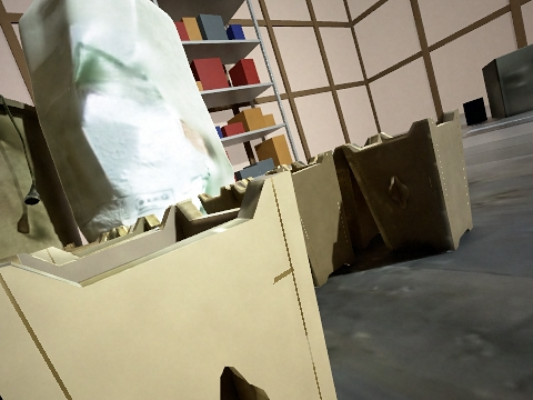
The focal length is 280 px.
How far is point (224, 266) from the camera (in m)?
0.081
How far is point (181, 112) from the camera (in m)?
0.684
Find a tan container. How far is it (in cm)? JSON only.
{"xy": [69, 347], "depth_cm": 5.9}
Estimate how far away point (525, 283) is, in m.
0.208
